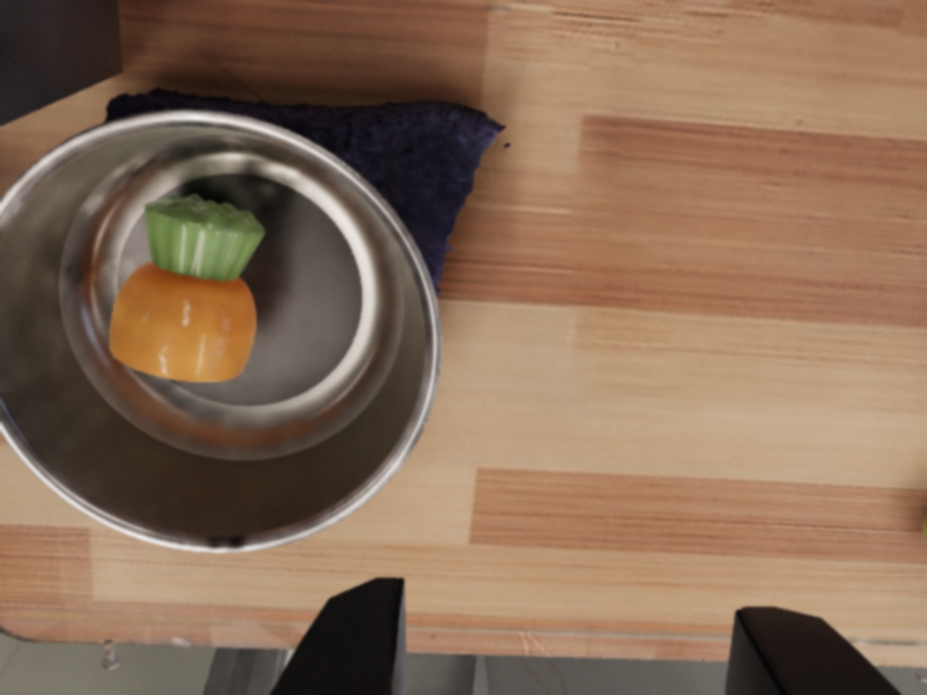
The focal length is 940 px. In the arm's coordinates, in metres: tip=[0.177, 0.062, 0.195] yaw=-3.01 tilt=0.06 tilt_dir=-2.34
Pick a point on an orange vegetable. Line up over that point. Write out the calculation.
Orange vegetable: pixel (196, 274)
Spot straight below the gripper: (493, 304)
Error right in the image ≈ -0.080 m
Error up in the image ≈ 0.026 m
Image right, in the arm's axes = (cos(yaw), sin(yaw)) = (cos(-3.01), sin(-3.01)) = (-0.991, -0.131)
Image up, in the arm's axes = (-sin(yaw), cos(yaw)) = (0.131, -0.991)
Move = error right × image right + error up × image up = -0.080 × (-0.991, -0.131) + 0.026 × (0.131, -0.991) = (0.083, -0.015) m
Goal = tip + move = (0.177, 0.062) + (0.083, -0.015) = (0.260, 0.047) m
Length of the move = √(0.083² + (-0.015)²) = 0.084 m
Lined up before the move (within 0.02 m)? 0.084 ≥ 0.02, so no
